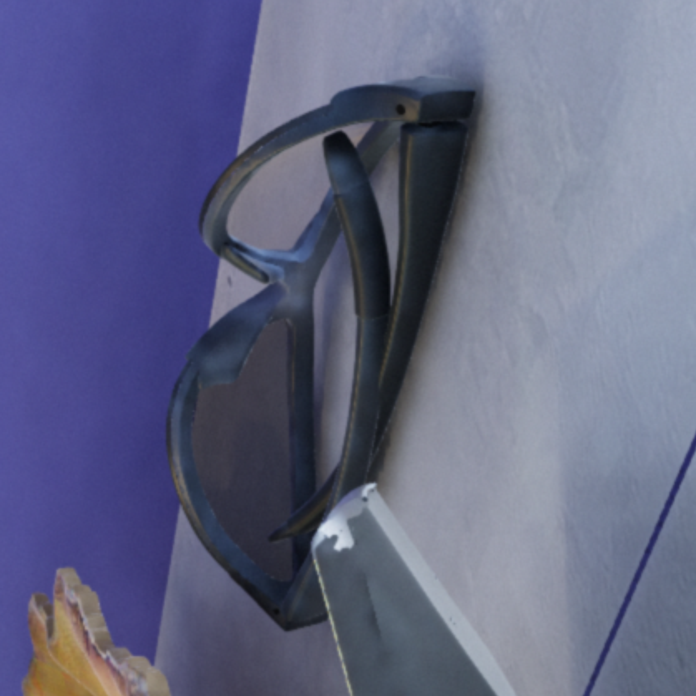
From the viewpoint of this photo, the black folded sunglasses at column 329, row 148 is 26.9 centimetres away.
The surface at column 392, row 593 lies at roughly 13.1 centimetres from the camera.
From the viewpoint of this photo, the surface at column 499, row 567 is 25.4 centimetres away.
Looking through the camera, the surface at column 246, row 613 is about 40.3 centimetres away.
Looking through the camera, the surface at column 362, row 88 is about 26.2 centimetres away.
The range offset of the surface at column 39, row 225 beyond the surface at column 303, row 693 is 7.8 centimetres.
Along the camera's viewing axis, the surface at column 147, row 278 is 45.7 centimetres out.
